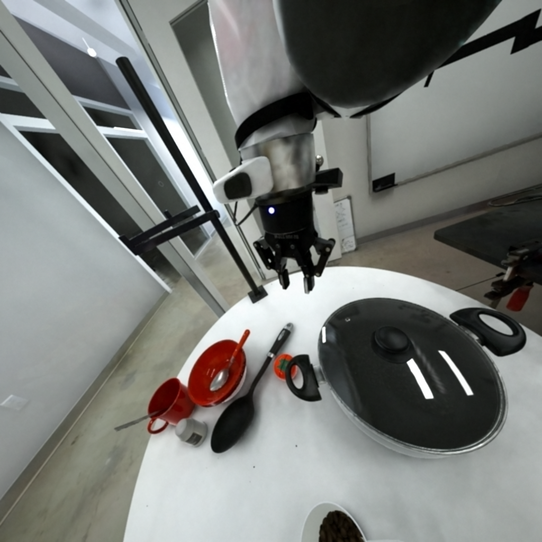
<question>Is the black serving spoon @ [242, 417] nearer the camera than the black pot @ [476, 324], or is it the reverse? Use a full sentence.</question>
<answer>Looking at the black serving spoon @ [242, 417] and the black pot @ [476, 324], what sits nearer the lens is the black pot.</answer>
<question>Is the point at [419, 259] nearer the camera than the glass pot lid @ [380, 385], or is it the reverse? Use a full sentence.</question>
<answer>Looking at the point at [419, 259] and the glass pot lid @ [380, 385], what sits nearer the lens is the glass pot lid @ [380, 385].</answer>
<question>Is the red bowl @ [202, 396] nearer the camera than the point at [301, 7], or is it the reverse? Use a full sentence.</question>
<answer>Looking at the red bowl @ [202, 396] and the point at [301, 7], what sits nearer the lens is the point at [301, 7].</answer>
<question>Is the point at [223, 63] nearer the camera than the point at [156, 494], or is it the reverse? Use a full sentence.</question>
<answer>Looking at the point at [223, 63] and the point at [156, 494], what sits nearer the lens is the point at [223, 63].</answer>
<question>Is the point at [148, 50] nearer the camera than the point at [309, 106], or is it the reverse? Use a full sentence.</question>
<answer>Looking at the point at [148, 50] and the point at [309, 106], what sits nearer the lens is the point at [309, 106].</answer>
